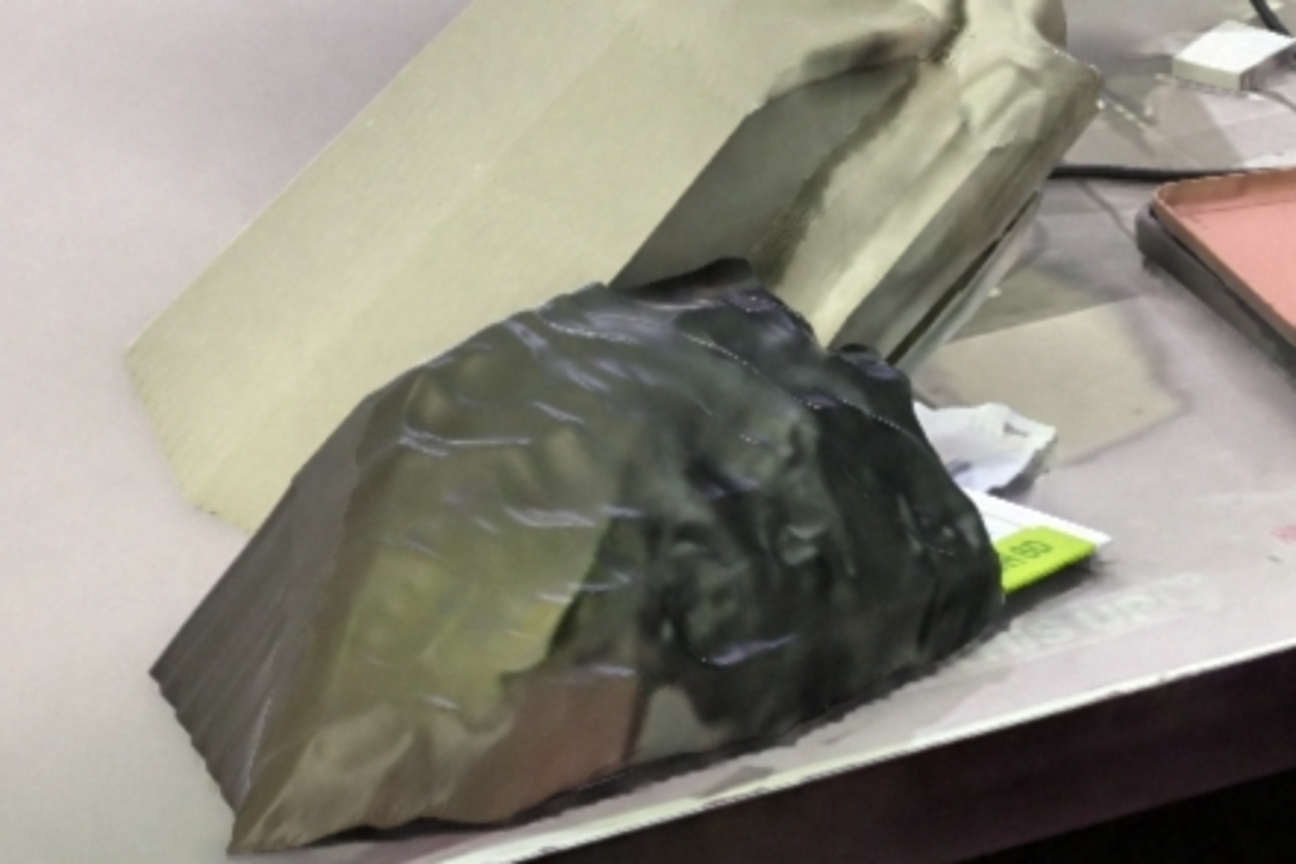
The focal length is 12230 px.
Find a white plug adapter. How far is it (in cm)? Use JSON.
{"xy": [1226, 48], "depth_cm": 294.6}
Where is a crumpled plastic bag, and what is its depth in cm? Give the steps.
Position in the image: (433, 612)
Edge pixels: (185, 729), (913, 407)
Size in pixels = √((913 - 185)² + (729 - 407)²) = 796 px
Actual size ≈ 18.1 cm
Depth = focal length · actual size / size in pixels = 12230 · 18.1 / 796 = 278.1 cm
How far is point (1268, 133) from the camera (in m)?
2.915
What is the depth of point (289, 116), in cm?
293.9
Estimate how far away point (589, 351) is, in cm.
267.5
